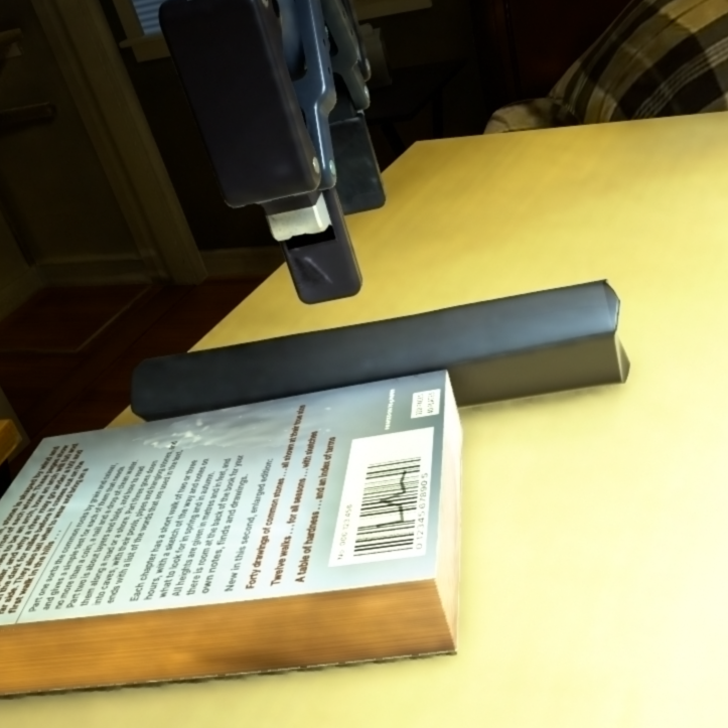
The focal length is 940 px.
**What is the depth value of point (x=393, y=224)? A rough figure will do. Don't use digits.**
fifty-seven centimetres

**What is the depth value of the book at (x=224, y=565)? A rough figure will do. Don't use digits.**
twenty-nine centimetres

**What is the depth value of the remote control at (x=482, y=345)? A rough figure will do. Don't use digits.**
thirty-four centimetres

